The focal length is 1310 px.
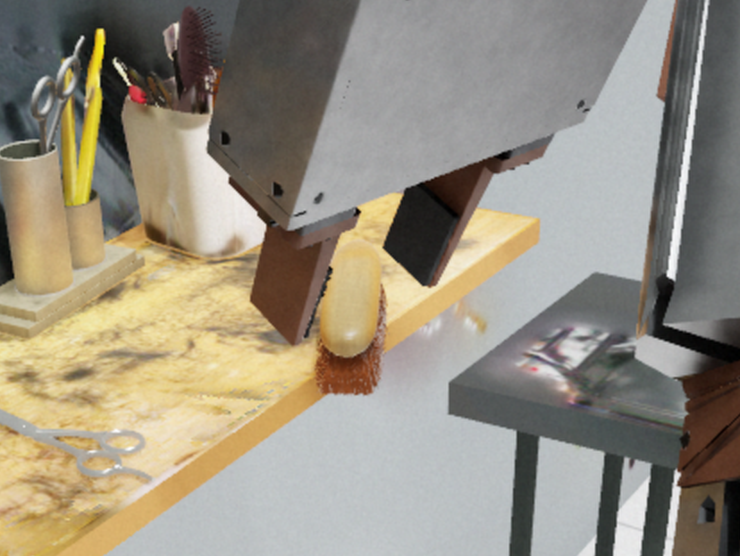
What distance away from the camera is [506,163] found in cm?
48.3

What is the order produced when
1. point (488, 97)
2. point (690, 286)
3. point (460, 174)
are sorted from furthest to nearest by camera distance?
point (460, 174)
point (488, 97)
point (690, 286)

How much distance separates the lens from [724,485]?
253 millimetres

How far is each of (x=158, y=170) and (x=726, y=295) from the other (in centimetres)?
70.3

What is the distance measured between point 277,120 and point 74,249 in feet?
1.624

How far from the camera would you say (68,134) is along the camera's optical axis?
0.857m

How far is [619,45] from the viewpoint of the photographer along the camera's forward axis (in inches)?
18.65

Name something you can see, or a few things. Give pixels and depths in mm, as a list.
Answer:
- tan cylindrical holder (45, 256): 816 mm
- large brown brush (342, 365): 736 mm

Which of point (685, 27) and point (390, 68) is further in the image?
point (390, 68)

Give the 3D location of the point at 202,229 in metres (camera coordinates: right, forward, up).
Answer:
(-0.116, 0.906, 0.033)

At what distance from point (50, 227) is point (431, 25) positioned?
18.91 inches

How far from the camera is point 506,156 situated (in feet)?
1.581

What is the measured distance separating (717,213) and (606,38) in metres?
0.227

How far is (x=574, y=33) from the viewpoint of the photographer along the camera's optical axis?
1.463ft

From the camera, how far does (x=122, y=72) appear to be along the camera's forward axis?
0.920 m

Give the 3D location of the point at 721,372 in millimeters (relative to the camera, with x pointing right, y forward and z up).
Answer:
(66, 262, -19)

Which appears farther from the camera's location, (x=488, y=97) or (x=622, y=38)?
(x=622, y=38)

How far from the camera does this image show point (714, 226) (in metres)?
0.247
